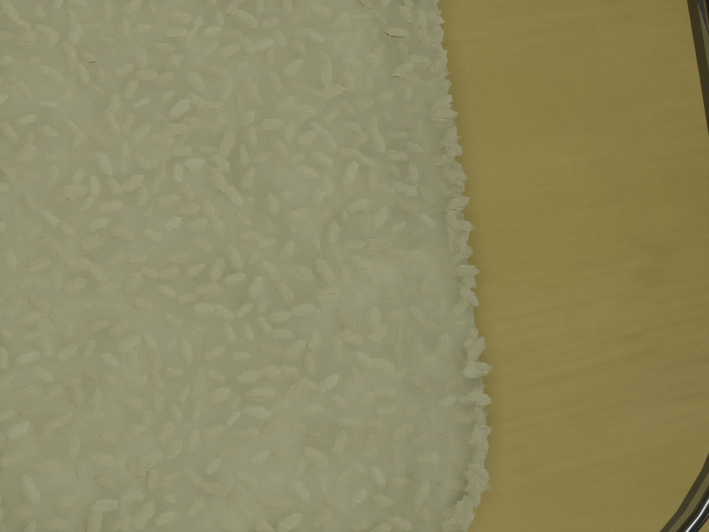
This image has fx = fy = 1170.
From the lens, the point at [126, 259] is about 22.0 centimetres away.
The point at [123, 137] lies at roughly 22.8 centimetres from the camera.
The distance from the camera to the point at [88, 267] comes out to 21.8 centimetres.
